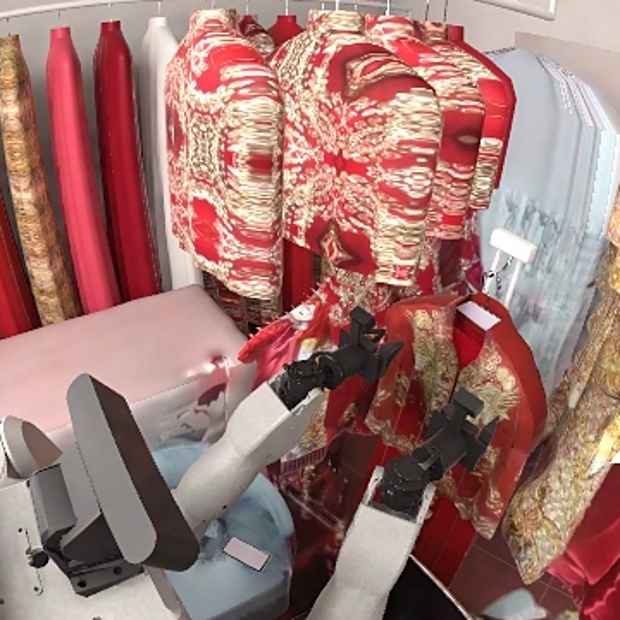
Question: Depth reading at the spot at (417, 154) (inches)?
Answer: 23.9

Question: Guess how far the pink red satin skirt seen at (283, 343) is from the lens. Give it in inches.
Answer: 42.3

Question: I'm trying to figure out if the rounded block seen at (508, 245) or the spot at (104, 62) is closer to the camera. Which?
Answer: rounded block seen at (508, 245)

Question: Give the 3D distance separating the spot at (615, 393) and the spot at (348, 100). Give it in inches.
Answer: 25.0

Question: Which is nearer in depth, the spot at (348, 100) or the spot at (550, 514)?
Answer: spot at (348, 100)

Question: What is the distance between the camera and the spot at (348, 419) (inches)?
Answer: 48.7

